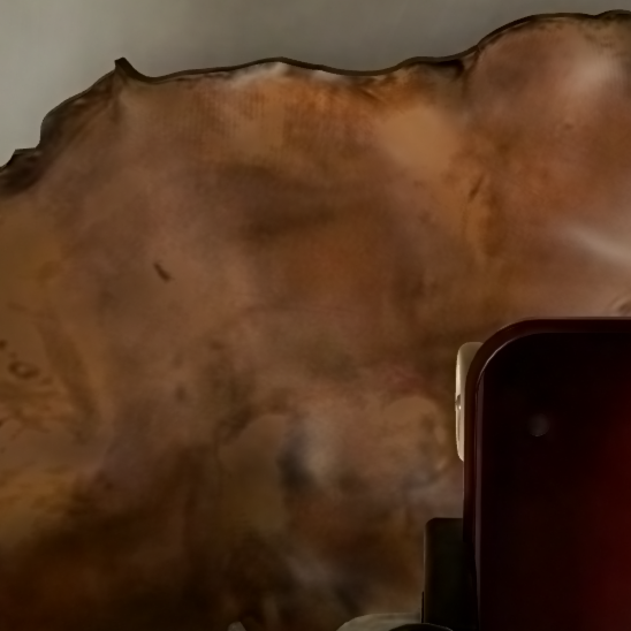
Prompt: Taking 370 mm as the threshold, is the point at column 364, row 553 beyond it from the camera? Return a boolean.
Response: false

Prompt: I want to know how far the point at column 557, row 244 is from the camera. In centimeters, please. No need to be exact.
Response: That's 23 cm.

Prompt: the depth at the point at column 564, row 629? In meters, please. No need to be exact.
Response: Approximately 0.17 m.

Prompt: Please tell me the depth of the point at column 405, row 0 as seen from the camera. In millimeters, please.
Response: 238 mm or so.

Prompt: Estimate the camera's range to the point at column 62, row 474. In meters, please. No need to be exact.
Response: The point at column 62, row 474 sits about 0.24 m away.

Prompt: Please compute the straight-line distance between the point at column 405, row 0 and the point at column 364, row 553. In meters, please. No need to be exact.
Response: 0.14 m

